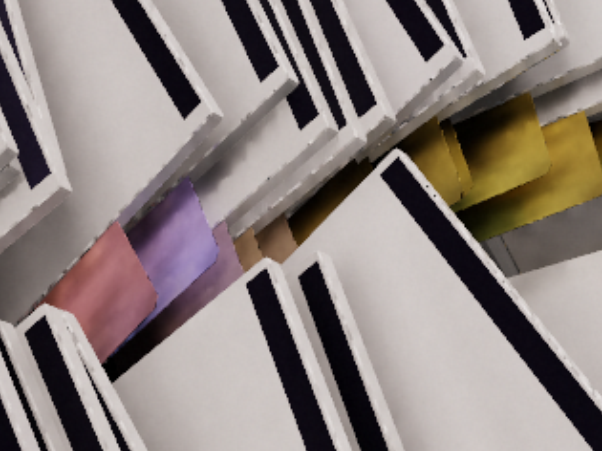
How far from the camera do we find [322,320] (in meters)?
0.170

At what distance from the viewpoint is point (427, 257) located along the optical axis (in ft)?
0.562

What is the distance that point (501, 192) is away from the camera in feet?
0.631

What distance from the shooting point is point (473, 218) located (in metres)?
0.197

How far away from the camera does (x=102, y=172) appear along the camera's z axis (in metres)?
0.188

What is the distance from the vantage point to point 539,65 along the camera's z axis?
199 millimetres

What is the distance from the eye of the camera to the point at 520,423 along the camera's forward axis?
15.6 centimetres

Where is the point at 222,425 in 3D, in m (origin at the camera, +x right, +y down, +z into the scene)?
(-0.008, 0.020, 0.164)

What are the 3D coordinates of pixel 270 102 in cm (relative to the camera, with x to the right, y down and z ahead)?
(-0.3, -1.4, 18.5)

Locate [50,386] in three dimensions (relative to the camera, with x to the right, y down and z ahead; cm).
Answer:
(-2.4, 1.6, 16.2)

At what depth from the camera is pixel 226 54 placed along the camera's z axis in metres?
0.191

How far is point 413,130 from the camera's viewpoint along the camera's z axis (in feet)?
0.635
